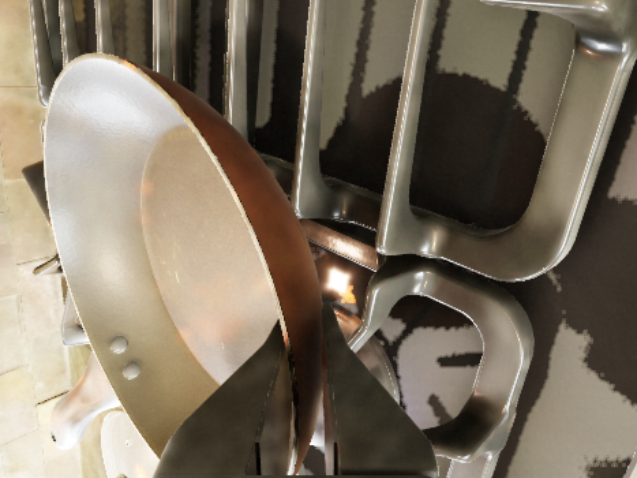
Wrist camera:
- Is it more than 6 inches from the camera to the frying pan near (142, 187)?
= yep
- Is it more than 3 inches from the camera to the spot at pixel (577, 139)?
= yep
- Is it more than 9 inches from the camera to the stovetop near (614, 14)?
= nope
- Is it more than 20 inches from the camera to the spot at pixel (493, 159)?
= nope
